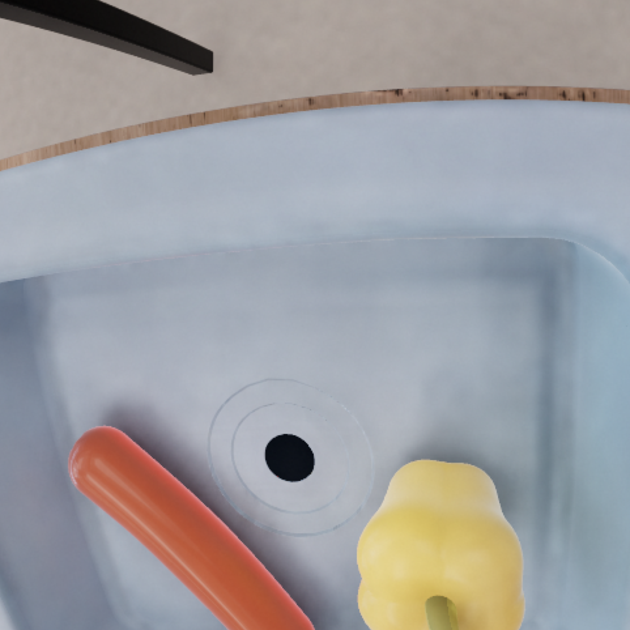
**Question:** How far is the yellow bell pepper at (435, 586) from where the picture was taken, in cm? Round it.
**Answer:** 14 centimeters

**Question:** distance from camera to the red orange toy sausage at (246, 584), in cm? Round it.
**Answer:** 19 centimeters

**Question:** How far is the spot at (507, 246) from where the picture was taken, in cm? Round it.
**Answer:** 17 centimeters

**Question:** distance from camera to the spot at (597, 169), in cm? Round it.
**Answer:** 11 centimeters

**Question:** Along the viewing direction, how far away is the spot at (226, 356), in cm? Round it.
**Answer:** 20 centimeters

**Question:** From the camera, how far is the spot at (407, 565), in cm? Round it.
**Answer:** 14 centimeters

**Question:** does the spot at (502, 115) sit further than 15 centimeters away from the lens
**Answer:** No

